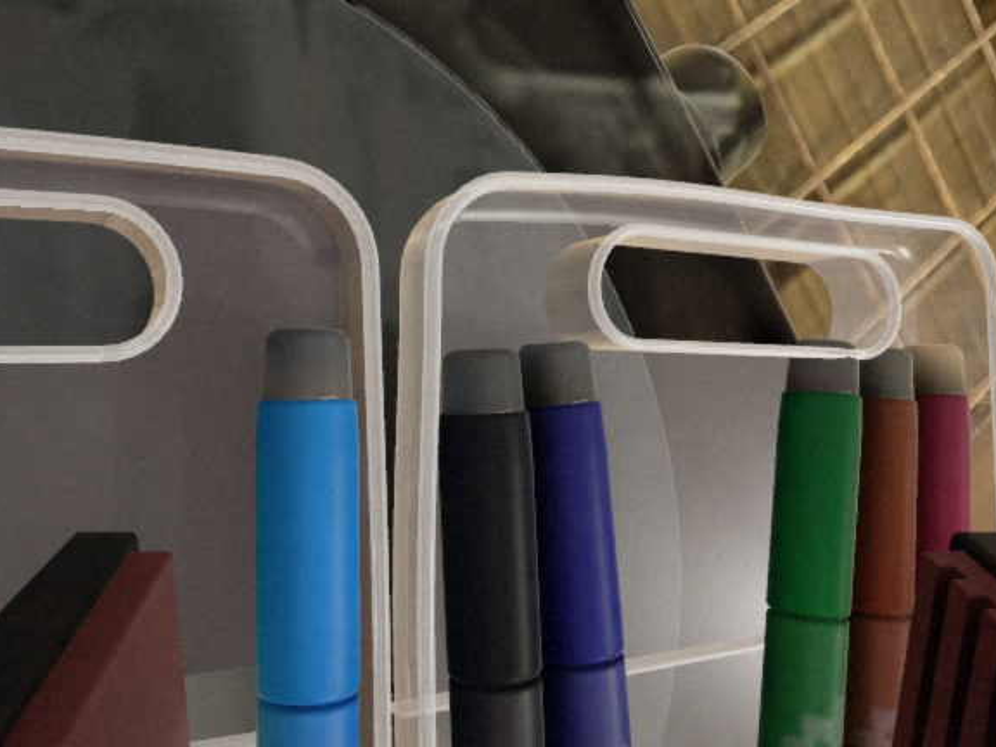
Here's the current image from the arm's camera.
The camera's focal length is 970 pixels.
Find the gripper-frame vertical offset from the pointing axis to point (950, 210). up 15 mm
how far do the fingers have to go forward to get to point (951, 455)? 75 mm
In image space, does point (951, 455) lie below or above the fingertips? above
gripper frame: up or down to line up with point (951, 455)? down
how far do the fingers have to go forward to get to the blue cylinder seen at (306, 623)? 26 mm
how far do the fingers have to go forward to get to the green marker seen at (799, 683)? 54 mm
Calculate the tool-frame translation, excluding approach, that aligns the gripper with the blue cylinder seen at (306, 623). left 22 mm / down 12 mm
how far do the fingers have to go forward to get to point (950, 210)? 171 mm
